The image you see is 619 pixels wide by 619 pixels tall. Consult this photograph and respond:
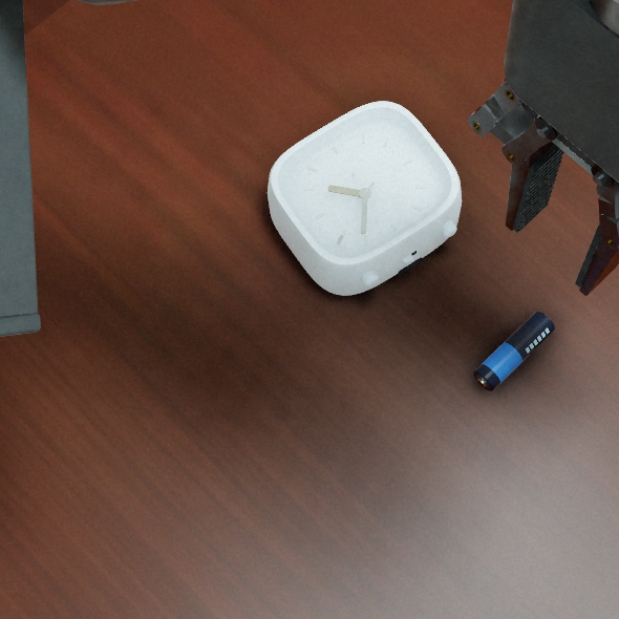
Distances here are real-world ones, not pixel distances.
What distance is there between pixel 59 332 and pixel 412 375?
190 millimetres

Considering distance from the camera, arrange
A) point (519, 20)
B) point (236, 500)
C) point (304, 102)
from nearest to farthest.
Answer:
point (519, 20)
point (236, 500)
point (304, 102)

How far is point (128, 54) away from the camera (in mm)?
807

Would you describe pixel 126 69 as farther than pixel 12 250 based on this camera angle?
Yes

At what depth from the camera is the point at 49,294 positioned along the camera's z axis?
753 mm

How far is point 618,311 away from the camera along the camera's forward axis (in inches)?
29.14

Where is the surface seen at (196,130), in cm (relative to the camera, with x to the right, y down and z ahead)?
(-6.4, -10.1, 78.7)

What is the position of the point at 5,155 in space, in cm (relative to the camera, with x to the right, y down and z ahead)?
(-10.4, -5.3, 47.7)

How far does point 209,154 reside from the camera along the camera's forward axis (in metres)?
0.78

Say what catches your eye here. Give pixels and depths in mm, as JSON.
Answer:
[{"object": "small white square clock", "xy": [332, 206], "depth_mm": 733}, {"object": "blue battery", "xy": [489, 382], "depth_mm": 714}]

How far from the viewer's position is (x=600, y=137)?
19.32 inches

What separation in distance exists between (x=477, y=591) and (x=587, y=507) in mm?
71

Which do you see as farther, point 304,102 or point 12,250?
point 304,102

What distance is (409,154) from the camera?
0.74 metres

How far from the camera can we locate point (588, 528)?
0.70m

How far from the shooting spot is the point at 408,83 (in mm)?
794

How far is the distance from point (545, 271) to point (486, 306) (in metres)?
0.04

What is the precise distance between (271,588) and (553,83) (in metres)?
0.32
